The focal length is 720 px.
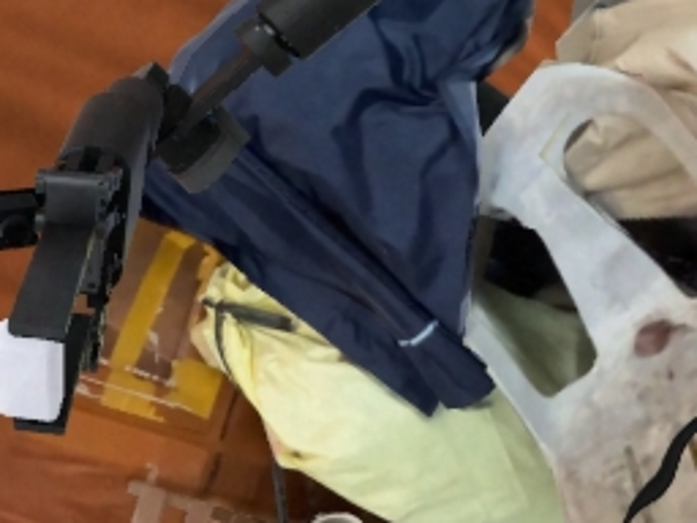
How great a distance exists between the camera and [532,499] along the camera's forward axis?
0.953 meters

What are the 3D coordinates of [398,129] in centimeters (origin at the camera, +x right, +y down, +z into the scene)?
(5.0, -12.9, 69.1)

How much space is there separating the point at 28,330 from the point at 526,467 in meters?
0.820

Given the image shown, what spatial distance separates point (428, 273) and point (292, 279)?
22.5 centimetres

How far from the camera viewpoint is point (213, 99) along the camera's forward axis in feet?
1.756

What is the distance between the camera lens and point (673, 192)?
2.185 ft

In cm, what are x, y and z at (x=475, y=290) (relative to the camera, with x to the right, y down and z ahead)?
(14.9, 3.1, 83.7)

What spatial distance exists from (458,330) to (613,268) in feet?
0.629

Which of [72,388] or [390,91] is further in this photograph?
[390,91]

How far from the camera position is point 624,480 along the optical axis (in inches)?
23.83

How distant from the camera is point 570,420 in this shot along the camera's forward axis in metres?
0.684

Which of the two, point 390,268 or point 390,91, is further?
point 390,268

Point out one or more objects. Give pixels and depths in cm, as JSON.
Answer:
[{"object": "cream plastic seat", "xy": [641, 314], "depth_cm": 65.6}]

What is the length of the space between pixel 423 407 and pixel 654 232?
0.362 m

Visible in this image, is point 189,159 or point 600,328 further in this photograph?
point 600,328

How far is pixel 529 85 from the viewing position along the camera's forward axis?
2.509 ft

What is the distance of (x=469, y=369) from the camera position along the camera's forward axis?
0.786 m

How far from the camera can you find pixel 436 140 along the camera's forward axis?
0.684 m
